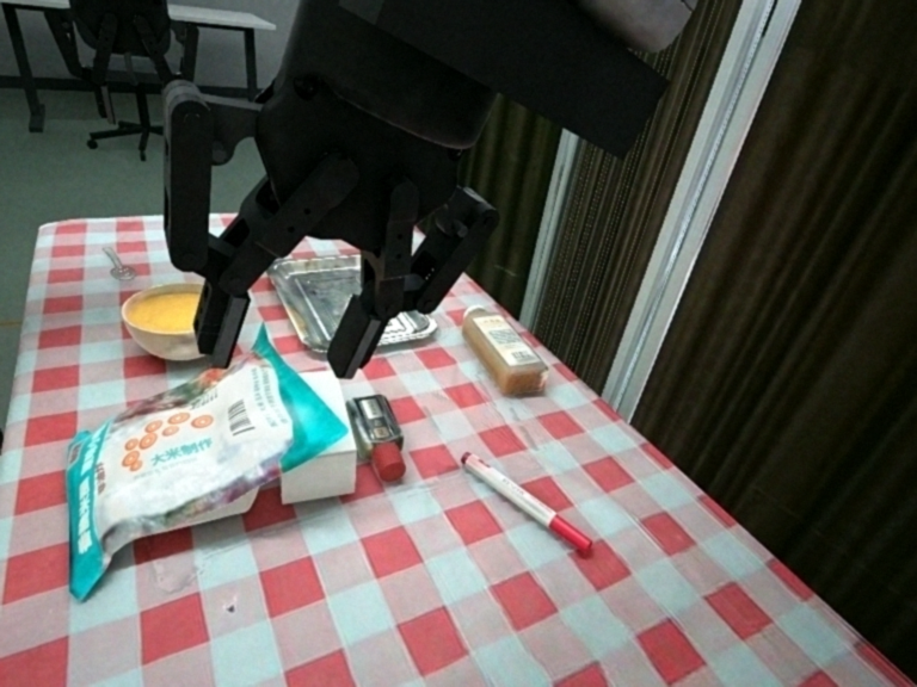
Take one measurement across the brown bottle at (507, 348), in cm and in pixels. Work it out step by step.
Actual span ≈ 6.3 cm
Opposite edges: (483, 367), (522, 338)
Span in the image = √((522 − 483)² + (367 − 338)²) = 49 px
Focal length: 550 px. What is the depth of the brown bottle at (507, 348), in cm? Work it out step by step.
Depth = focal length × actual span ÷ span in the image = 550 × 6.3 ÷ 49 = 70.7 cm
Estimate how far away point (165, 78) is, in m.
0.59
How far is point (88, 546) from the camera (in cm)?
40.6
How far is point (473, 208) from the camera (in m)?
0.25
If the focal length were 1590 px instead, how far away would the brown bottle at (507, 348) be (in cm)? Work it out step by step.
Depth = focal length × actual span ÷ span in the image = 1590 × 6.3 ÷ 49 = 204.4 cm
